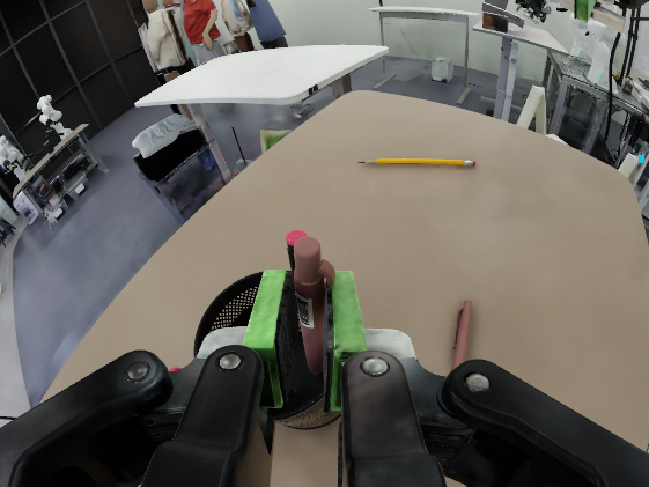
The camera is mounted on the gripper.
Tell me the distance between the camera and the yellow pencil at 393,162. Round it.

In this image, the depth of the yellow pencil at 393,162 is roughly 36 cm.

From the camera's viewpoint, is the spot at 308,94 closer in than the dusty pink pen at 307,282? Reply YES or NO.

NO

How far from the camera would you say the spot at 454,145 is? Round it.

The distance from the camera to the spot at 454,145 is 37 cm.

Compute the depth of the spot at 348,245 in camera coordinates. Round it.

In this image, the depth of the spot at 348,245 is roughly 29 cm.

Depth reading at the spot at 574,246? Round it.

Along the camera's viewing axis, the spot at 574,246 is 23 cm out.

what depth is the spot at 377,48 at
Round it.

The spot at 377,48 sits 90 cm from the camera.

